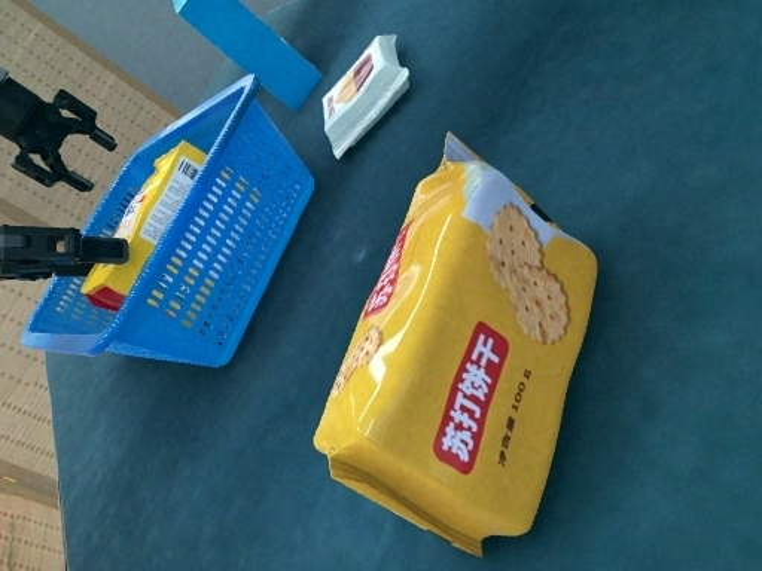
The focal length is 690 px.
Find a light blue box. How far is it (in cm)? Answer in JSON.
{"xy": [298, 73], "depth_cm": 77.2}
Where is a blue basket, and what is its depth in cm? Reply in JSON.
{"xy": [136, 335], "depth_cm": 51.0}
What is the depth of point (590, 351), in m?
0.299
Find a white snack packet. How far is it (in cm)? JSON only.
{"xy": [354, 91], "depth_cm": 59.6}
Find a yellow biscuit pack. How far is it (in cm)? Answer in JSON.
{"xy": [415, 400], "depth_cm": 24.3}
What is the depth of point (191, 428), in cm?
56.2
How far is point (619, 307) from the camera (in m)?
0.300
